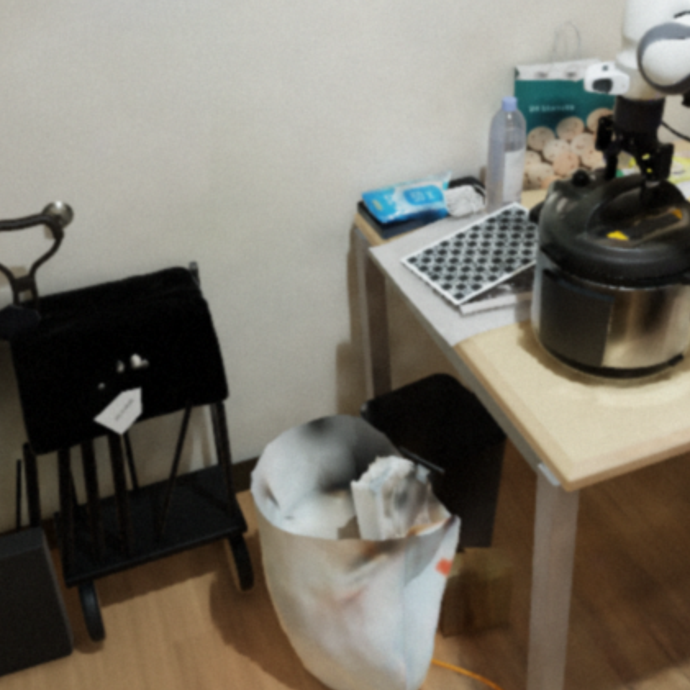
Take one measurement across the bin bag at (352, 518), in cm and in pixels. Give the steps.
Real span ≈ 52.8 cm
Endpoints: (316, 678), (373, 426)
Span in pixels = √((373 - 316)² + (678 - 426)²) = 258 px
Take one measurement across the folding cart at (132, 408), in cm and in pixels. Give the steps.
Real span ≈ 40.6 cm
Endpoints: (26, 436), (227, 384)
Span in pixels = √((227 - 26)² + (436 - 384)²) = 208 px
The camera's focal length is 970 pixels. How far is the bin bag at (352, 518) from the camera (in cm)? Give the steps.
Distance = focal length · real span / span in pixels = 970 · 52.8 / 258 = 198.5 cm
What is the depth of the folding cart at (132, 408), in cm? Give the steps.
Distance = focal length · real span / span in pixels = 970 · 40.6 / 208 = 189.3 cm
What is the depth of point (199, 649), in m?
2.120
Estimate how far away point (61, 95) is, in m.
1.835
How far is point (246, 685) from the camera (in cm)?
204.4
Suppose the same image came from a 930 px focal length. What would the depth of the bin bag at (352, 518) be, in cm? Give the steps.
Distance = focal length · real span / span in pixels = 930 · 52.8 / 258 = 190.3 cm
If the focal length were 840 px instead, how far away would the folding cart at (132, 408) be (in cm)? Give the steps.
Distance = focal length · real span / span in pixels = 840 · 40.6 / 208 = 164.0 cm
